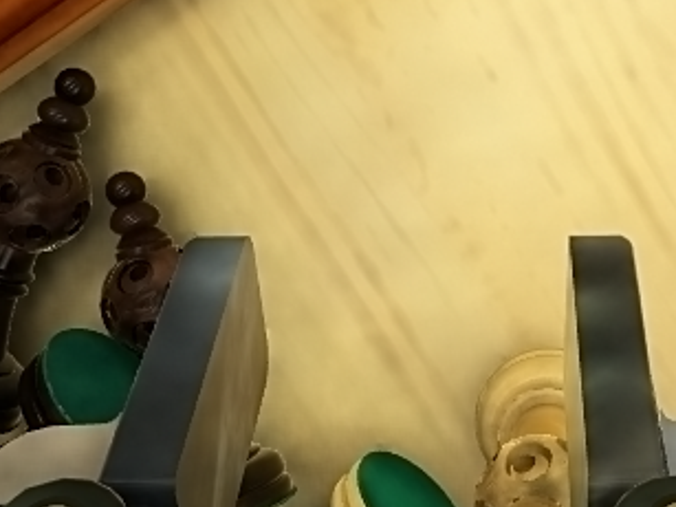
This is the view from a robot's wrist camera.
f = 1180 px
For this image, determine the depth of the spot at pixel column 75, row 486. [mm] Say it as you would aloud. One hundred four millimetres.
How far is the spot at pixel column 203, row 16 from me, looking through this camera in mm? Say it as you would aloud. Two hundred thirty-one millimetres.
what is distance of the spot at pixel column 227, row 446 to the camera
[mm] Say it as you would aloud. One hundred twenty-seven millimetres.
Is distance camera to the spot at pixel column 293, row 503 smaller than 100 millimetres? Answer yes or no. No.
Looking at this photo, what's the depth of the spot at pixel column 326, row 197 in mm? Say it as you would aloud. Two hundred thirty-two millimetres.
